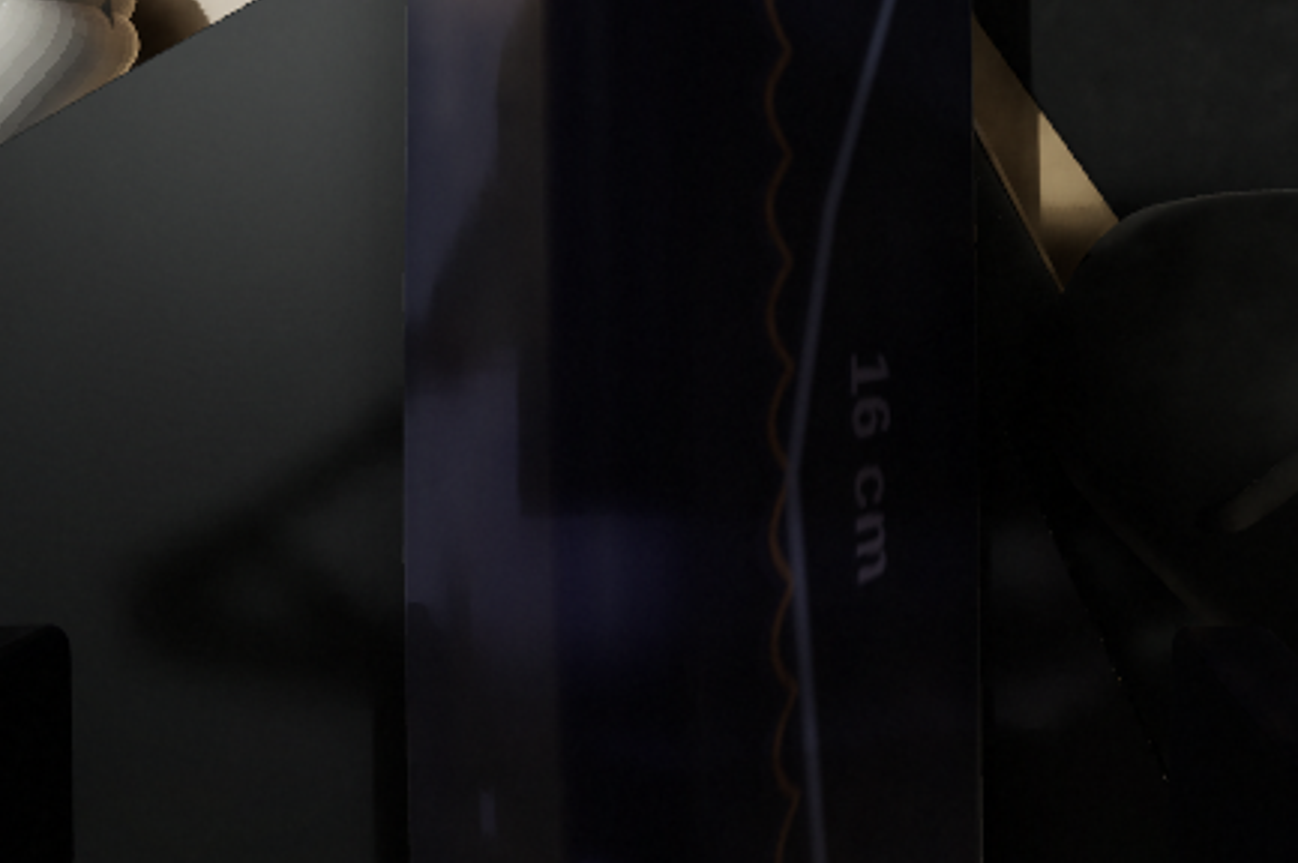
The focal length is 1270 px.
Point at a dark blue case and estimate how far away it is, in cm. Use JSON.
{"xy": [687, 705], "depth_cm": 10.1}
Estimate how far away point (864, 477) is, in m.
0.126
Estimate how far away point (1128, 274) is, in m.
0.156
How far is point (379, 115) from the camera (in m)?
0.151
